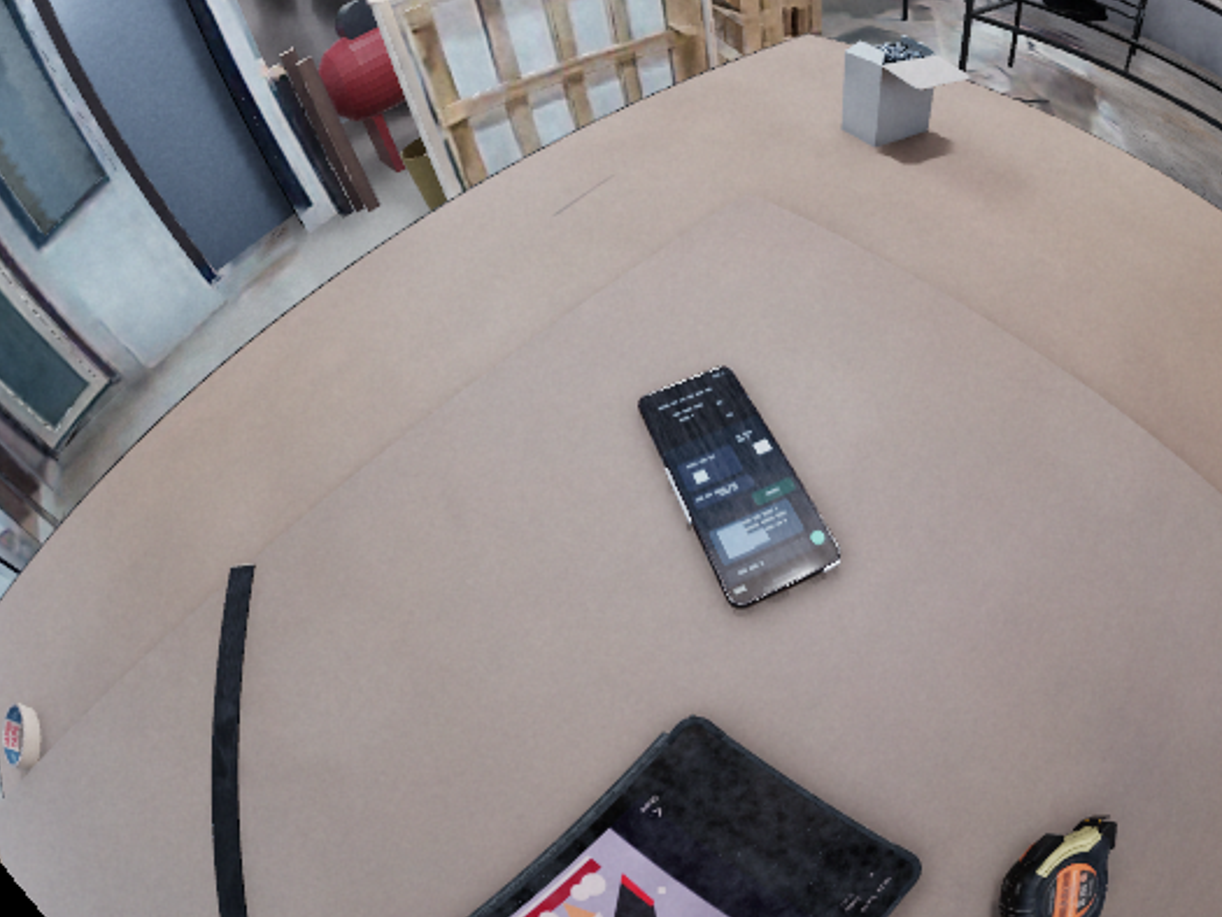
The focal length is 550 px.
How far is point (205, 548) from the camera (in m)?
0.390
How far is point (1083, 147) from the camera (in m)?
0.595
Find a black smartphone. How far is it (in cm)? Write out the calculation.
Pixel: (762, 506)
Edges: (682, 509), (786, 458)
Span in pixels = √((786 − 682)² + (509 − 458)²) = 116 px
Physical span ≈ 7.8 cm
Distance = focal length × physical span ÷ span in pixels = 550 × 7.8 ÷ 116 = 37.0 cm
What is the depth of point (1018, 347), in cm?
38.8
